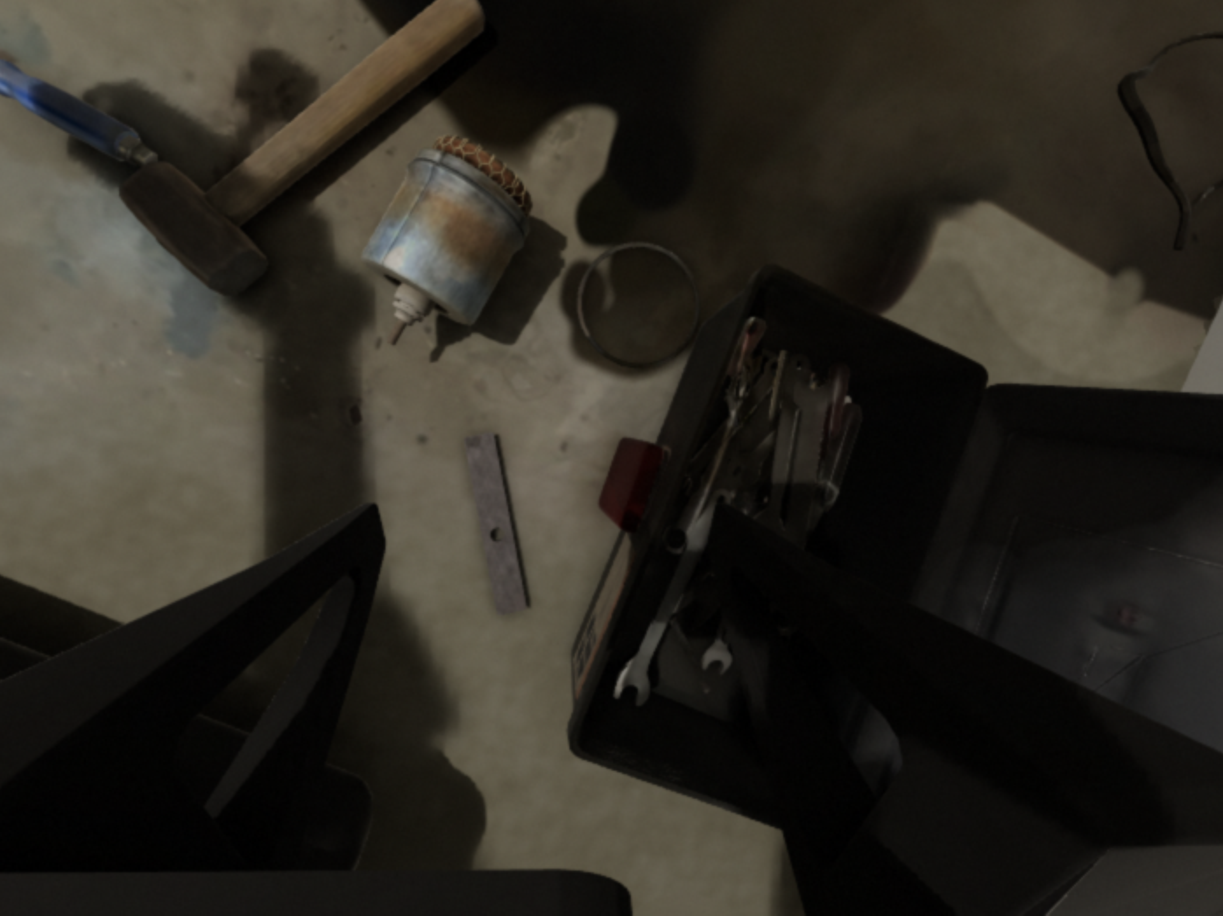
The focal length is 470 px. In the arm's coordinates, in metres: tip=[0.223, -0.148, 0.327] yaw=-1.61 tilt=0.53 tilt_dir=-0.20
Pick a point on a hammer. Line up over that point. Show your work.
Hammer: at (186, 230)
Where the gripper would land: (522, 452)
Error right in the picture ≈ -0.232 m
Error up in the picture ≈ 0.159 m
Picture right, in the arm's axes = (cos(yaw), sin(yaw)) = (cos(-1.61), sin(-1.61)) = (-0.039, -0.999)
Picture up, in the arm's axes = (-sin(yaw), cos(yaw)) = (0.999, -0.039)
Move = error right * picture right + error up * picture up = -0.232 * (-0.039, -0.999) + 0.159 * (0.999, -0.039) = (0.168, 0.226) m
Goal = tip + move = (0.223, -0.148) + (0.168, 0.226) = (0.391, 0.078) m
Length of the move = sqrt(0.168^2 + 0.226^2) = 0.282 m
Lined up before moving (within 0.02 m)? 0.282 >= 0.02, so no
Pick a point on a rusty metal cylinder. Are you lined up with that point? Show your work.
Rusty metal cylinder: at (426, 256)
Where the gripper would land: (522, 452)
Error right in the picture ≈ -0.061 m
Error up in the picture ≈ 0.129 m
Picture right, in the arm's axes = (cos(yaw), sin(yaw)) = (cos(-1.61), sin(-1.61)) = (-0.039, -0.999)
Picture up, in the arm's axes = (-sin(yaw), cos(yaw)) = (0.999, -0.039)
Move = error right * picture right + error up * picture up = -0.061 * (-0.039, -0.999) + 0.129 * (0.999, -0.039) = (0.131, 0.056) m
Goal = tip + move = (0.223, -0.148) + (0.131, 0.056) = (0.354, -0.092) m
Length of the move = sqrt(0.131^2 + 0.056^2) = 0.142 m
Lined up (within 0.02 m)? 0.142 >= 0.02, so no
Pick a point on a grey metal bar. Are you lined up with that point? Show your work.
Grey metal bar: at (503, 578)
Where the gripper would land: (522, 452)
Error right in the picture ≈ -0.014 m
Error up in the picture ≈ -0.100 m
Picture right, in the arm's axes = (cos(yaw), sin(yaw)) = (cos(-1.61), sin(-1.61)) = (-0.039, -0.999)
Picture up, in the arm's axes = (-sin(yaw), cos(yaw)) = (0.999, -0.039)
Move = error right * picture right + error up * picture up = -0.014 * (-0.039, -0.999) + (-0.100) * (0.999, -0.039) = (-0.099, 0.018) m
Goal = tip + move = (0.223, -0.148) + (-0.099, 0.018) = (0.124, -0.130) m
Length of the move = sqrt((-0.099)^2 + 0.018^2) = 0.101 m
Lined up (within 0.02 m)? 0.101 >= 0.02, so no
